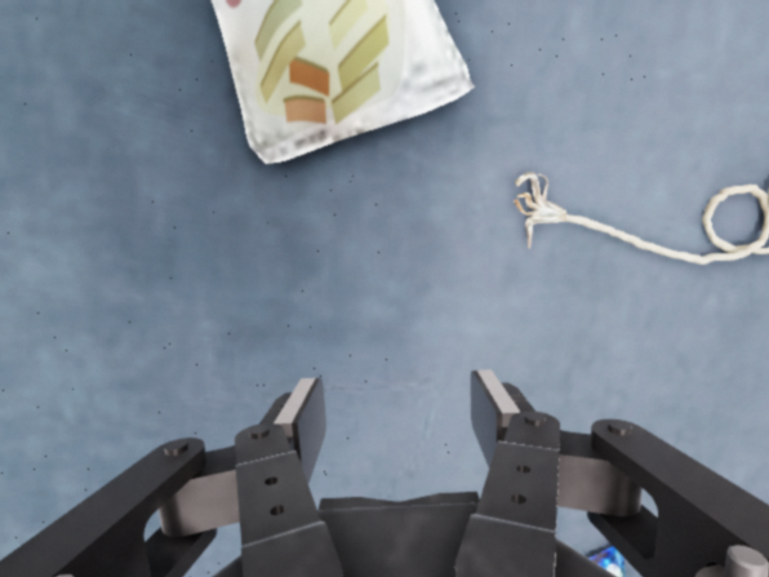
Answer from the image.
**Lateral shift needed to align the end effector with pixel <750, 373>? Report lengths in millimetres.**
Right 213 mm.

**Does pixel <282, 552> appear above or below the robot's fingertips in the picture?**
Below.

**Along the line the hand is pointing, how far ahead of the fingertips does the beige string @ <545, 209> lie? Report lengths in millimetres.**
92 mm.

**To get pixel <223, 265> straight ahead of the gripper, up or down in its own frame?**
Up.

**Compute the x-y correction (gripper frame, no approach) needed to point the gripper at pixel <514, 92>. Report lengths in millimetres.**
Right 60 mm, up 126 mm.

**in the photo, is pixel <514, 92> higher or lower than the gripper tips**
Higher.

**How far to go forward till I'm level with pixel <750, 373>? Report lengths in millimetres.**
101 mm.

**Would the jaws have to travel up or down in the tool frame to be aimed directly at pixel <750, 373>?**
Down.

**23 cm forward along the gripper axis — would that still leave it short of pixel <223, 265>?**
No.

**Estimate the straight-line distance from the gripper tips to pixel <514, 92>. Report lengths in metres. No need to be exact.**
0.17 m.

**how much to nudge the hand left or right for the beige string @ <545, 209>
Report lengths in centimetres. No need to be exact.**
Right 8 cm.

